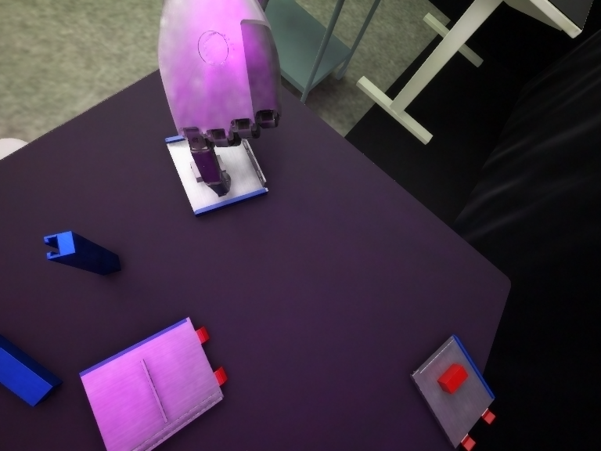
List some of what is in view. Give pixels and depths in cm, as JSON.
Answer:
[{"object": "table", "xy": [572, 24], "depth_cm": 85.3}, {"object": "blue post", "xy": [94, 260], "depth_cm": 21.2}, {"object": "cart", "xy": [309, 45], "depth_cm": 128.7}]

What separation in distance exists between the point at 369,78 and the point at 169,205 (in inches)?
65.23

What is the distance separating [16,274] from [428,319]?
1.505 ft

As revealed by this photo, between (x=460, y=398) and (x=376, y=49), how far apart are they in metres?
1.948

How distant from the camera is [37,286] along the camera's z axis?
0.807 ft

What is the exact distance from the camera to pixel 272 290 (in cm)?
30.4

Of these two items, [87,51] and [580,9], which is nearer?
[580,9]

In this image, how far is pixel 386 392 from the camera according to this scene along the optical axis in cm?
30.5

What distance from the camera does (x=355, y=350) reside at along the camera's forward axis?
0.310 meters

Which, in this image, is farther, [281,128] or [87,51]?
[87,51]

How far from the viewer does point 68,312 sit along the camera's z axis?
0.808 feet

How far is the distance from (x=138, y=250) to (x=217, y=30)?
22.3 cm

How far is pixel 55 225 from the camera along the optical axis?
0.264 m

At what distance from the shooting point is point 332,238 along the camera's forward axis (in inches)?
13.61

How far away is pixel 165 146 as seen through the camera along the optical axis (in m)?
0.321

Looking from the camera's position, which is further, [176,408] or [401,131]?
[401,131]

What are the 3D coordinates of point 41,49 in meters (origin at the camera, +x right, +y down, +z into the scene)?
(-1.084, -0.734, 1.084)

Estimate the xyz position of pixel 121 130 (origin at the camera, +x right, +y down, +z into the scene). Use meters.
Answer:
(-0.215, -0.114, 0.312)
